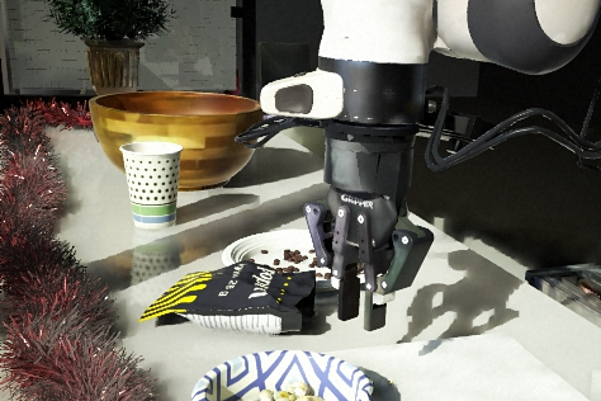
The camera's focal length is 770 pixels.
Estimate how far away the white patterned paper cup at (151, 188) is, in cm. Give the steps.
Physical size ≈ 13.5 cm
Edges: (151, 142), (151, 228)
Size in the image = 228 − 142 = 86 px
Distance = focal length × physical size ÷ size in the image = 770 × 13.5 ÷ 86 = 120.9 cm
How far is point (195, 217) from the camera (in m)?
1.211
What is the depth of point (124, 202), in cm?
126.8
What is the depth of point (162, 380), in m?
0.714
